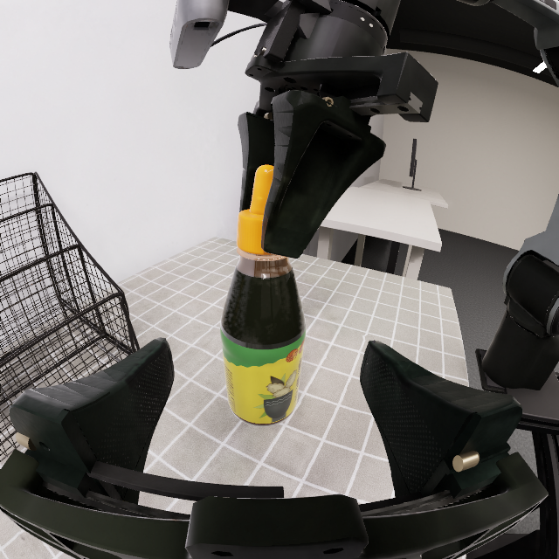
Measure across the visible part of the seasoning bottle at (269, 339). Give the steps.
True size ≈ 5.2 cm
Edge pixels: (220, 333), (303, 344)
Size in the image = √((303 − 220)² + (344 − 333)²) = 84 px
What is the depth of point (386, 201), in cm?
147.8
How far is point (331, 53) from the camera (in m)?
0.10
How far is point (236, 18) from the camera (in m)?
0.52
